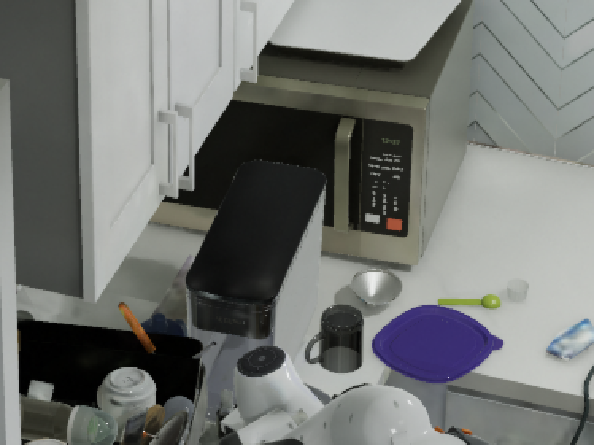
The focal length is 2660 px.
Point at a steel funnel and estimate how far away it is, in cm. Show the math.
Pixel: (374, 291)
Endpoints: (351, 287), (401, 287)
Size in the image = 401 - 351 = 50 px
Actual size: about 8.6 cm
Depth = focal length * actual size / size in the image = 2660 * 8.6 / 50 = 457.5 cm
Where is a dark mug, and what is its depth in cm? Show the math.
Pixel: (340, 337)
Endpoints: (334, 305), (334, 373)
Size in the image = 373 - 305 = 68 px
Actual size: about 10.8 cm
Depth = focal length * actual size / size in the image = 2660 * 10.8 / 68 = 422.5 cm
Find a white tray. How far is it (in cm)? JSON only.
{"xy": [356, 7], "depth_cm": 453.5}
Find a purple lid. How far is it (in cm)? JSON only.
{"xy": [443, 345], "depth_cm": 430.2}
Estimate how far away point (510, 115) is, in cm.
475.4
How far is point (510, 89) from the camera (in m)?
4.727
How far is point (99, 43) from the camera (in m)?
3.597
